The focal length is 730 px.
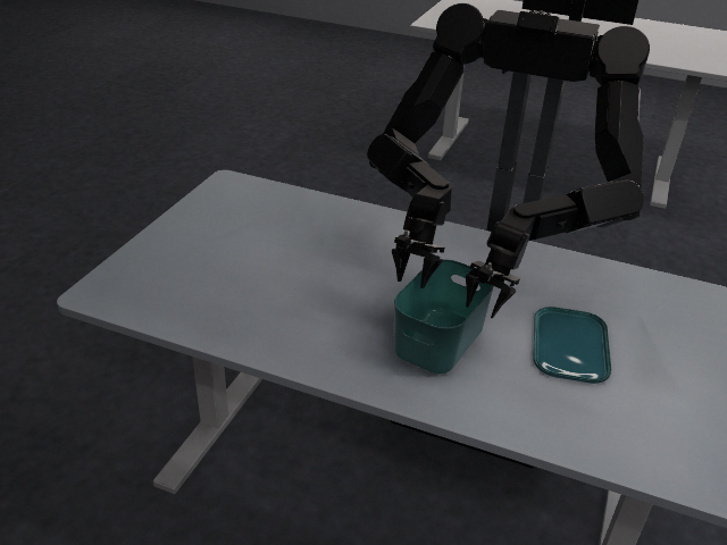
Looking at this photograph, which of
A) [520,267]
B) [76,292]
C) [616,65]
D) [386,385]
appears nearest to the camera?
[386,385]

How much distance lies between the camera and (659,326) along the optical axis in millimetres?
1812

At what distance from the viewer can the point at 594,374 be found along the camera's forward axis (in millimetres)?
1658

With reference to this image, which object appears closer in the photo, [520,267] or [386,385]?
[386,385]

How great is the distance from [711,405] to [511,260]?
0.55 m

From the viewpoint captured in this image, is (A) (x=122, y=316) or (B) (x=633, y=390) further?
(A) (x=122, y=316)

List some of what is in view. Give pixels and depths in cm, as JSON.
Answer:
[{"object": "teal plastic lid", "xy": [584, 359], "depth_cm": 169.7}]

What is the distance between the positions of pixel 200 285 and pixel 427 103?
2.439 ft

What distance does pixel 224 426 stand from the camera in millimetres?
2471

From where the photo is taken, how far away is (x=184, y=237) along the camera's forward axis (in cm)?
205.4

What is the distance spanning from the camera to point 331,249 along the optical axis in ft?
6.68

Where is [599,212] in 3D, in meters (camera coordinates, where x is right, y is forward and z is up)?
(0.522, 1.618, 0.132)

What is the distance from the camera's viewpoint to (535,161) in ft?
6.84

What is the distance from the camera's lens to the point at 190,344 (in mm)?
1688

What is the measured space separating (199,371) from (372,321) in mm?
786

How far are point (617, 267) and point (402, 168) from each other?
0.70 m

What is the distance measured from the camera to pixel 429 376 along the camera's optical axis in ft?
5.36

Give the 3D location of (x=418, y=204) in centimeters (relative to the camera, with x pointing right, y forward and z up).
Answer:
(12.3, 163.2, 15.1)
